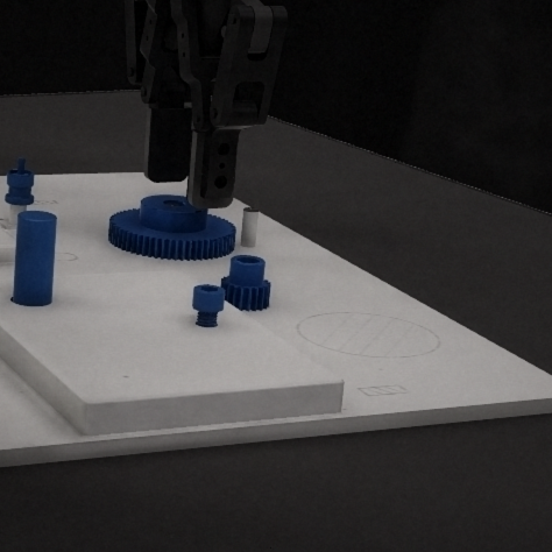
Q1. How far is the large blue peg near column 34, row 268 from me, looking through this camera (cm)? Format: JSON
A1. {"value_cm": 76}

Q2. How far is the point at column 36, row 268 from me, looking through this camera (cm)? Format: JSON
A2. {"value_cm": 76}

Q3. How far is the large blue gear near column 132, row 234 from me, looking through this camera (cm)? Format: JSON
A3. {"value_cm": 91}

